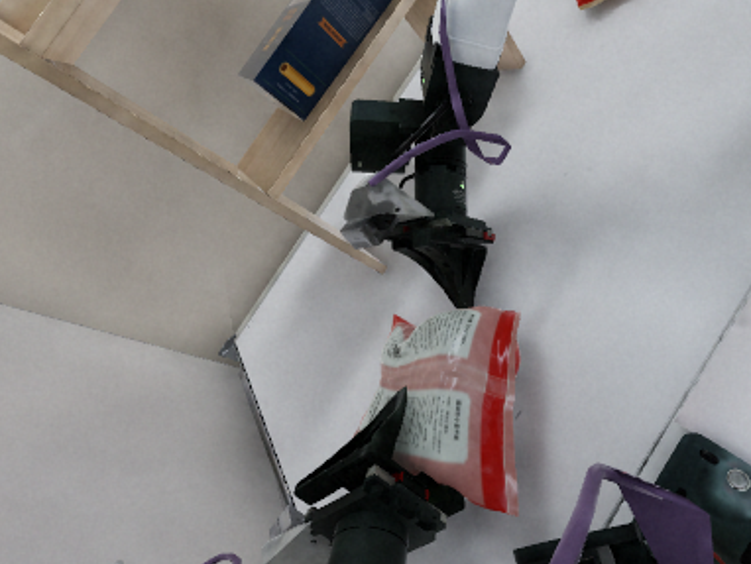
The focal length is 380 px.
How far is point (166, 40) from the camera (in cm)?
60.1
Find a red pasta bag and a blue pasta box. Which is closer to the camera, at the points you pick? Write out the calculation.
Red pasta bag: at (453, 411), depth ≈ 30.9 cm
Blue pasta box: at (309, 56), depth ≈ 46.0 cm
Comparison: 30.9 < 46.0
Closer: red pasta bag
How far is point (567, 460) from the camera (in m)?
0.320
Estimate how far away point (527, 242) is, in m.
0.444
